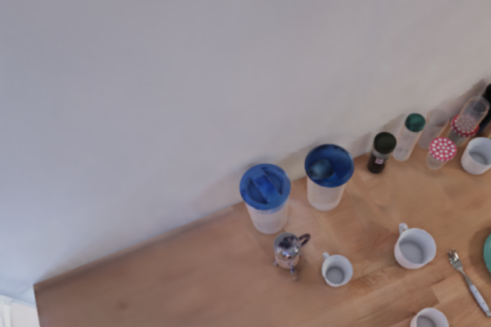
how wide would u say the wide white vessel located at (408, 245) is
A rough figure will do. Answer: 11 cm
Quick check: width of the clear pitcher located at (321, 182)? A rough figure will do. Answer: 12 cm
Can you tell how far the wide white vessel located at (408, 245) is from the camera? A rough figure will do. Answer: 121 cm
How far away does the clear pitcher located at (321, 182) sit from the point where this was shot? A rough figure will do. Answer: 107 cm
